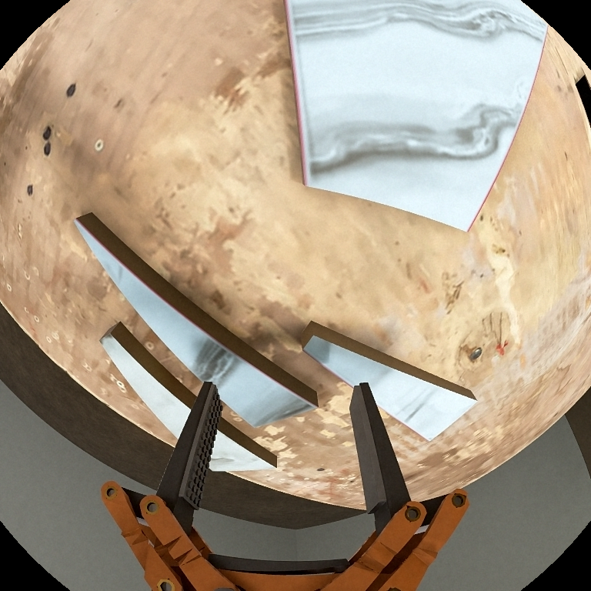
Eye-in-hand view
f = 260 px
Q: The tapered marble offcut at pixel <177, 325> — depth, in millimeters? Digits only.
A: 147
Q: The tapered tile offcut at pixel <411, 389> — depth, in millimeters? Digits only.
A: 185
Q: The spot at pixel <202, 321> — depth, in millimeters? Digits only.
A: 154
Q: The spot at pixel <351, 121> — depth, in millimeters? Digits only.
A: 99
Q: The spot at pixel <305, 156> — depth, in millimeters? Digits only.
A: 107
